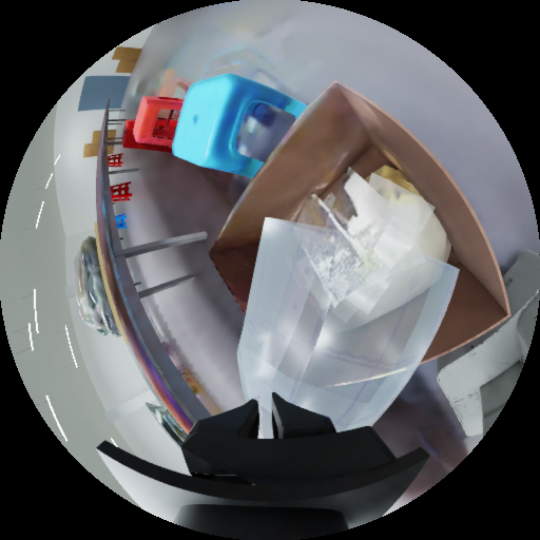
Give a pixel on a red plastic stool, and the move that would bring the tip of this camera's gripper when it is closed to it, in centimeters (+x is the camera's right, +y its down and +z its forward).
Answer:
(141, 121), offset (-66.4, -86.9, 47.1)

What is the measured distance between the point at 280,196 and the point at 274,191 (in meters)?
0.044

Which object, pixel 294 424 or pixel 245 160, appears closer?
pixel 294 424

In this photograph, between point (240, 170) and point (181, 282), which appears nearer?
point (240, 170)

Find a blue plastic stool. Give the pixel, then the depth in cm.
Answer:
[208, 118], 39.5 cm

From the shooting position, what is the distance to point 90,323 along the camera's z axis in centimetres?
101.8

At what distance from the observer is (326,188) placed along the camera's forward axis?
619mm

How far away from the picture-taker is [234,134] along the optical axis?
1.445ft

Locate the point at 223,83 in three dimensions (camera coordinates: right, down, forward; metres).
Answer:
(-0.131, -0.519, 0.324)

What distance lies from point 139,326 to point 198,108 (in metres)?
0.865

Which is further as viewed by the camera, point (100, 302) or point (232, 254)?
point (100, 302)

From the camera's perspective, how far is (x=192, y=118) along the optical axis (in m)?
0.441

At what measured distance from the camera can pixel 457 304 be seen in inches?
10.46

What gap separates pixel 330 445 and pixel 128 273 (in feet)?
3.377

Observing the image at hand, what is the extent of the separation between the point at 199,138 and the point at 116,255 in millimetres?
764

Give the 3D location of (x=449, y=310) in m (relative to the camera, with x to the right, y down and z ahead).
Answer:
(0.406, 0.092, 0.276)

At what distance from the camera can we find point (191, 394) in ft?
1.895

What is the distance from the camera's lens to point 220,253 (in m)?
0.585

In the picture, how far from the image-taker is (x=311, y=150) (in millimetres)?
369
